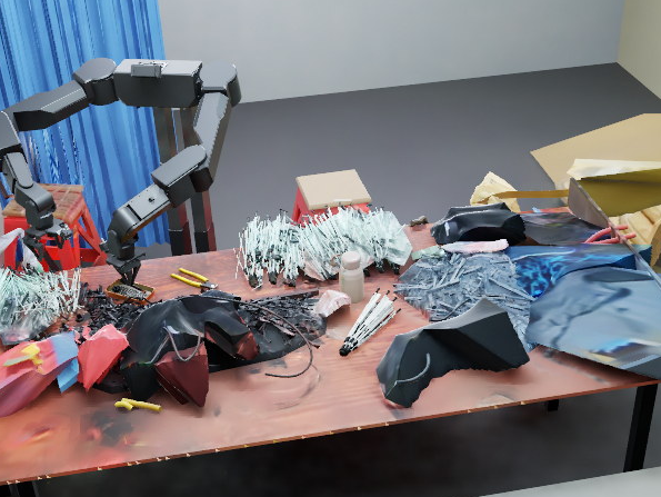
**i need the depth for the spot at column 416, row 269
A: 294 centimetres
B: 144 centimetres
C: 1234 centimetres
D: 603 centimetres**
A

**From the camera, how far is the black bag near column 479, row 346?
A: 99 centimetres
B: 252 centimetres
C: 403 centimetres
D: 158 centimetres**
B

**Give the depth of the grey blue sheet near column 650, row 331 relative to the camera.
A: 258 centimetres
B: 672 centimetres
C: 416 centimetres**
A

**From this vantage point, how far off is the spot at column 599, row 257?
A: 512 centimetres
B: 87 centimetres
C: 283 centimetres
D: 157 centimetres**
C

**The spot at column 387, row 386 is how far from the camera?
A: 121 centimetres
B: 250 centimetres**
B

